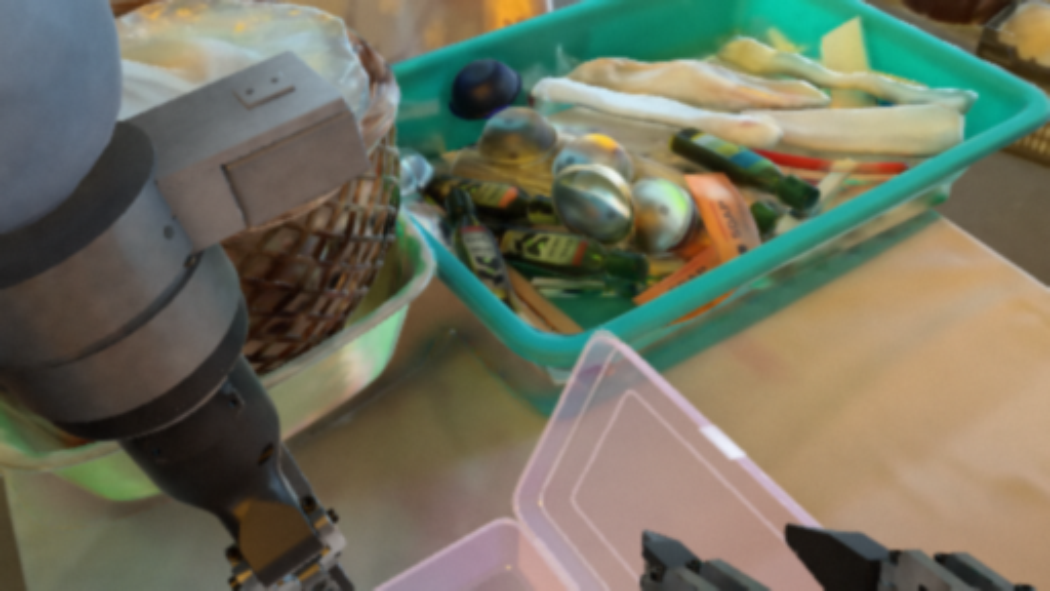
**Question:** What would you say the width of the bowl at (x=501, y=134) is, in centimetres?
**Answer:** 5.7 centimeters.

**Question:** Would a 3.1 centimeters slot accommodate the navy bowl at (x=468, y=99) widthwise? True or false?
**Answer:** False.

